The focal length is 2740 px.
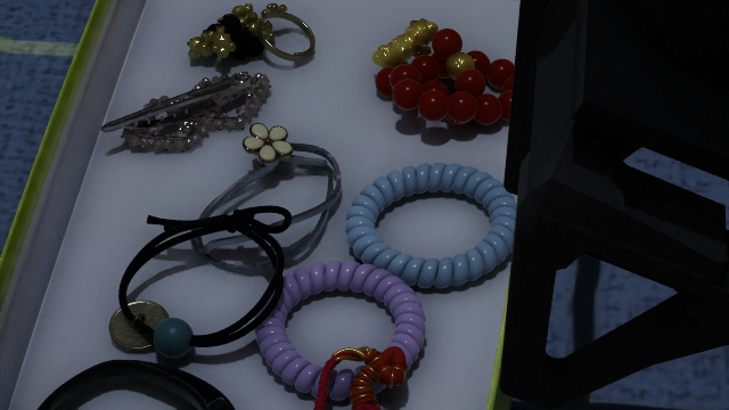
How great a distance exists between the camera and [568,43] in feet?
2.026

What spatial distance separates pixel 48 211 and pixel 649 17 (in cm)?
32.5

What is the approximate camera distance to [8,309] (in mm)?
841

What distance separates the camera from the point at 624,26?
1.983 feet

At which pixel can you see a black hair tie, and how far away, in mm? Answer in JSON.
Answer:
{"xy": [149, 320], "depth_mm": 855}

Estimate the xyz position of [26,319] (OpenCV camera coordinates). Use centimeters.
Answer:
(-10.5, 3.6, 85.5)

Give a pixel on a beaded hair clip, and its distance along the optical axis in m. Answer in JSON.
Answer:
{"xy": [130, 123], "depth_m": 0.914}

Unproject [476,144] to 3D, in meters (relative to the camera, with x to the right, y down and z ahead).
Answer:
(0.037, -0.020, 0.915)

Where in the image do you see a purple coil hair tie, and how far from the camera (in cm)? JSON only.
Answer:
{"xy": [392, 293], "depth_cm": 85.1}

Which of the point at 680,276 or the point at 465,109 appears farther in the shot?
the point at 465,109

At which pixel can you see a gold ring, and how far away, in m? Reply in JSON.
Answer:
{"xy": [273, 10], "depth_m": 0.953}

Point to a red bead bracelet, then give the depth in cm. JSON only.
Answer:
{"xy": [415, 80], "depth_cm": 91.8}

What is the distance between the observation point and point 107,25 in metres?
0.939

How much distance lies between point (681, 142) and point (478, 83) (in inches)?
13.01

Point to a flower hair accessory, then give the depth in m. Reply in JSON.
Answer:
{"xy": [279, 149], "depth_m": 0.898}

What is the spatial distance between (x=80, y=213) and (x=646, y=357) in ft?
1.011

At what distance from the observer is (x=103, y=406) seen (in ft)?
2.737

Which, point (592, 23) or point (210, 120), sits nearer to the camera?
point (592, 23)

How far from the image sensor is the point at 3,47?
37.96 inches

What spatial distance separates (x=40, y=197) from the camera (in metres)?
0.873

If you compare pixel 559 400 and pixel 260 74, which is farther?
pixel 260 74

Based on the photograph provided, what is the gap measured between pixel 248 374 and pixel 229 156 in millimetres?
102

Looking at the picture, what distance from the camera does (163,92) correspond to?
0.943m
